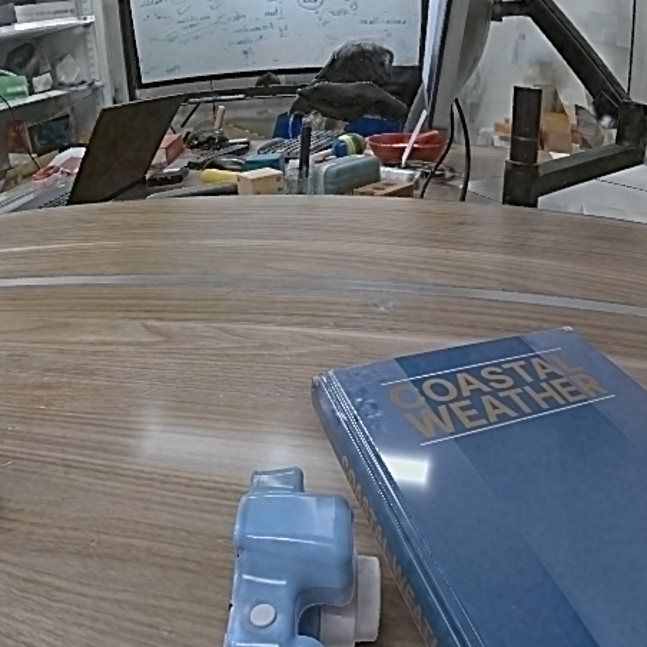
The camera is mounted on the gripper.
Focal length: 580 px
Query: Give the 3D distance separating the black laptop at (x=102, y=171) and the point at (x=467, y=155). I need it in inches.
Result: 23.8 inches
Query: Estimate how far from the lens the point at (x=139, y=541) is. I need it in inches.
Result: 9.1 inches
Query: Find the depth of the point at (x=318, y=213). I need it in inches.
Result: 24.8 inches
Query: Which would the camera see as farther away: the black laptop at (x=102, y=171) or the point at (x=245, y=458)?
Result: the black laptop at (x=102, y=171)
